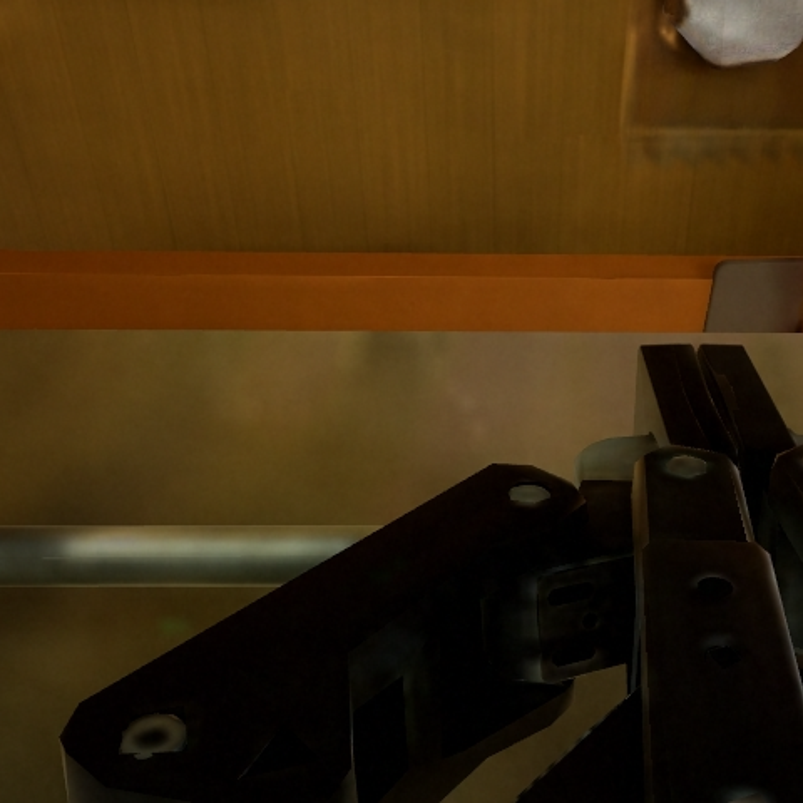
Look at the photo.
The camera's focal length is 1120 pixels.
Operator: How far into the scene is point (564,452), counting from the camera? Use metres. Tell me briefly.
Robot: The camera sees point (564,452) at a depth of 0.21 m.
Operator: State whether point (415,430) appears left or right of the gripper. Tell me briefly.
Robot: To grasp point (415,430), the jaws have to slide left.
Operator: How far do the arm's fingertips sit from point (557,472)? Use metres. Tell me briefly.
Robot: Point (557,472) lies roughly 0.04 m from the fingertips.
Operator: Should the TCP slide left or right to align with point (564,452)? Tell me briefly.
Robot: Point (564,452) lies to the gripper's left.
